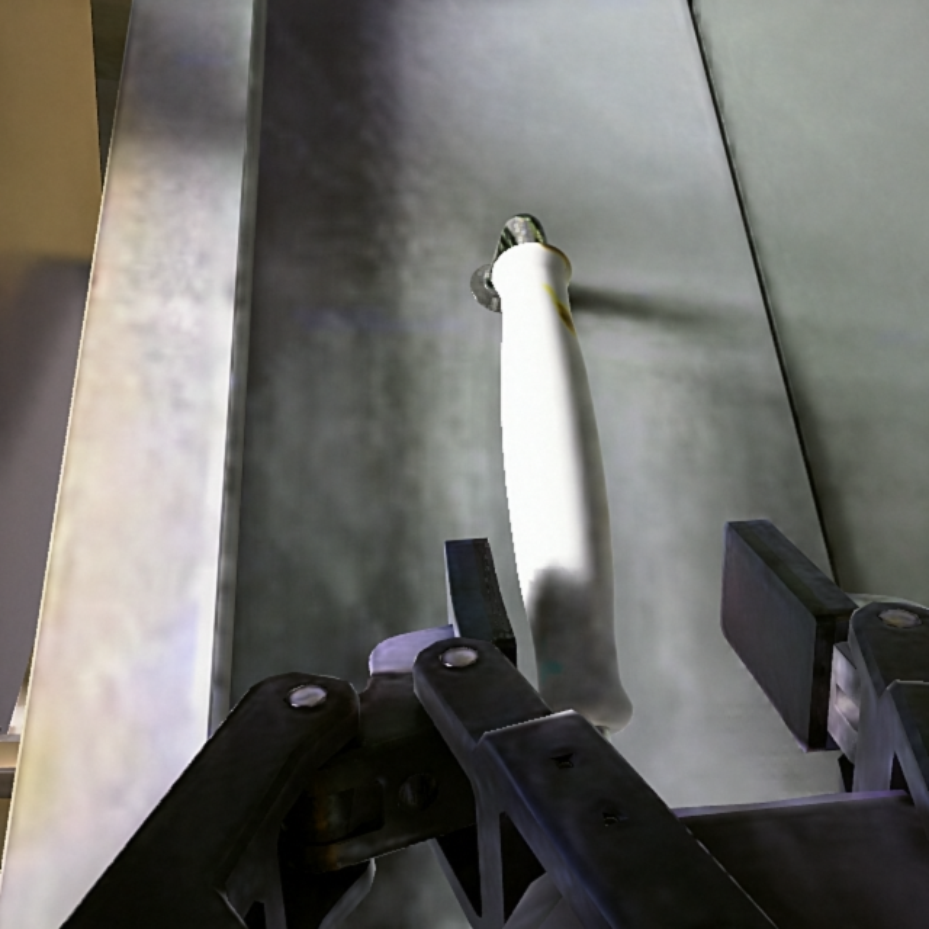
> Please tell me the depth of the spot at pixel (592, 12) as seen from the camera.
Options: 157 millimetres | 582 millimetres | 302 millimetres
302 millimetres
> Is the spot at pixel (251, 517) inside 140 millimetres of the manipulator's finger tips?
Options: Yes | No
Yes
> Check the distance from my fingertips to the spot at pixel (147, 61).
Options: 229 millimetres | 157 millimetres
157 millimetres
> How much up or down, in end-effector terms, separates the jaws' aim from the spot at pixel (592, 12)?
Options: 108 millimetres up | 108 millimetres down
108 millimetres up
